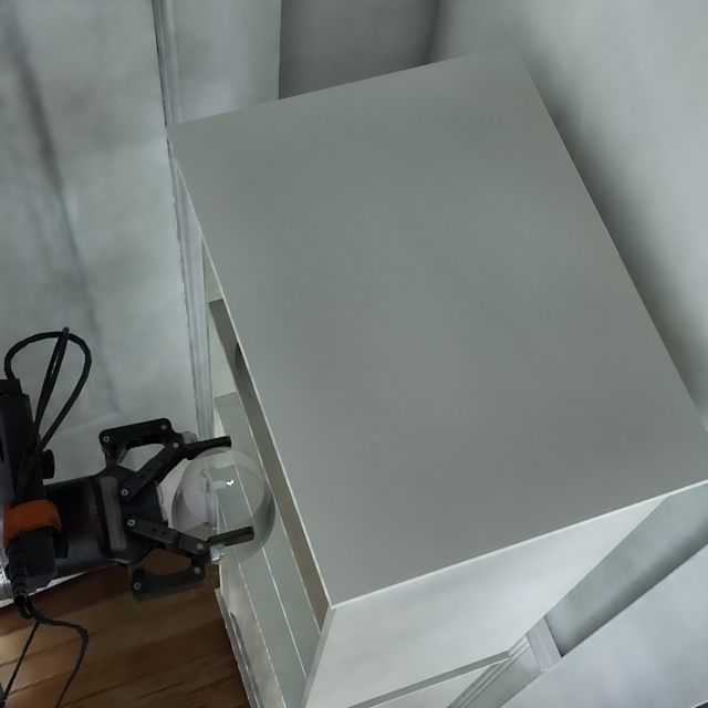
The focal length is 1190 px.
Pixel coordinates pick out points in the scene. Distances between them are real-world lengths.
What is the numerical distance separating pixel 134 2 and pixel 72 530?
1.521ft

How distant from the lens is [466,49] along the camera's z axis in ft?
3.881

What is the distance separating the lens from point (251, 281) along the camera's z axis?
0.906m

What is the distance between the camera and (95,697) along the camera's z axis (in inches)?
90.38

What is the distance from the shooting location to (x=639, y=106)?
0.897 metres

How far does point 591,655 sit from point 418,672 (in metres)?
0.232

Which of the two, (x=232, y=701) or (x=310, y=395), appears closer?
(x=310, y=395)

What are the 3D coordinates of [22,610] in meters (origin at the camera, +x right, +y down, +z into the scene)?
(-0.227, 0.176, 0.817)

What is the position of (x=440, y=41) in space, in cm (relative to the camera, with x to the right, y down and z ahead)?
(9.1, -32.6, 124.1)

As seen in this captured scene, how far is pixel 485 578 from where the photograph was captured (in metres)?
1.024

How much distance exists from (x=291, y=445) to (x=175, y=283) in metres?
0.706

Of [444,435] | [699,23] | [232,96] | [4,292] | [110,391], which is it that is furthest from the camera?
[110,391]

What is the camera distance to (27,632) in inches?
91.82

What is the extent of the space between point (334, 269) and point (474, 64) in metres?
0.235

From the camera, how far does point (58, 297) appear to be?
1433mm

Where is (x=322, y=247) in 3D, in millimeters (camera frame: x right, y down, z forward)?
(-24, -83, 924)

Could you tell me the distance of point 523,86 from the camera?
1.006 m

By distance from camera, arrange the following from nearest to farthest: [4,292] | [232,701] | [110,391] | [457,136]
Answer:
[457,136] → [4,292] → [110,391] → [232,701]

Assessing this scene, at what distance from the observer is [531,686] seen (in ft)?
5.142

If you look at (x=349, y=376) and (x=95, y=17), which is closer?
(x=349, y=376)

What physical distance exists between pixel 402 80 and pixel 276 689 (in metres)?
1.116

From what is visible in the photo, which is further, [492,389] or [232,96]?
[232,96]

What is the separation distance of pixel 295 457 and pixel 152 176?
54.2cm
